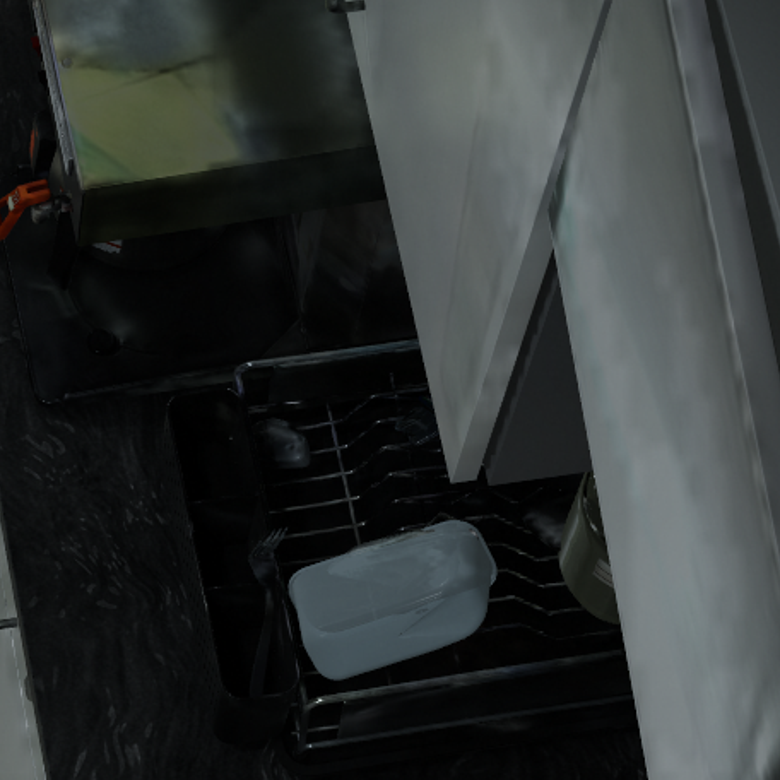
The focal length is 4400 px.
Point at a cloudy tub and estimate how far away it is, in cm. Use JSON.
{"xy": [423, 577], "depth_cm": 337.7}
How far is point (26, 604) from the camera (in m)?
3.576
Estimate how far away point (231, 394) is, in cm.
349.8
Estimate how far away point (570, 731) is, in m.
3.482
